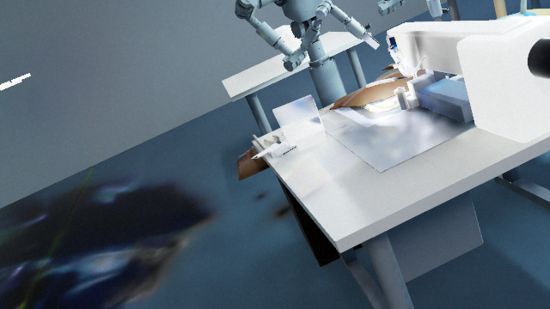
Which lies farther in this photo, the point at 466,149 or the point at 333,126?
the point at 333,126

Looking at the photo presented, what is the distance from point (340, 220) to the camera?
1136mm

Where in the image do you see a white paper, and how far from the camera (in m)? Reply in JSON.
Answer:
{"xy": [278, 148], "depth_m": 1.750}

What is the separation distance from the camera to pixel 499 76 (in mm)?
1062

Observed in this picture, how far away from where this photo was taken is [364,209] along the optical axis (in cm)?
113.7

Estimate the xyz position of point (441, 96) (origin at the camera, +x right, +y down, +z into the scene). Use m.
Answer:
(0.591, -0.206, 1.443)

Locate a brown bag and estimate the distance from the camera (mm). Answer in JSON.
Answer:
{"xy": [246, 171], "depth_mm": 2067}

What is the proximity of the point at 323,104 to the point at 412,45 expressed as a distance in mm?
1075

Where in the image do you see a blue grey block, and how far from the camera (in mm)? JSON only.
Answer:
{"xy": [430, 96], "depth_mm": 1487}

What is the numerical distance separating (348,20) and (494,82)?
99.1 cm

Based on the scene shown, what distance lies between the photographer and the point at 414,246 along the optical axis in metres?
1.436

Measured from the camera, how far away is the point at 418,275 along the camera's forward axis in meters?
1.477

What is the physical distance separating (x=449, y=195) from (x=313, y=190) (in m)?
0.435

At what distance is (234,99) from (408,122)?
6.743 feet

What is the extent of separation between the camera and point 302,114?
1639 mm

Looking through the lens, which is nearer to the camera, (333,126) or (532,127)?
(532,127)

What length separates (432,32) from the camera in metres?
1.373

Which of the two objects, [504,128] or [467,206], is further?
[467,206]

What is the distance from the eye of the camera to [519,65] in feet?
3.348

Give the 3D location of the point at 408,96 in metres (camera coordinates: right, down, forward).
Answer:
(0.561, -0.243, 1.703)

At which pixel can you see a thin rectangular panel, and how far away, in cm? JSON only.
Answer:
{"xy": [290, 120], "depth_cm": 165.3}
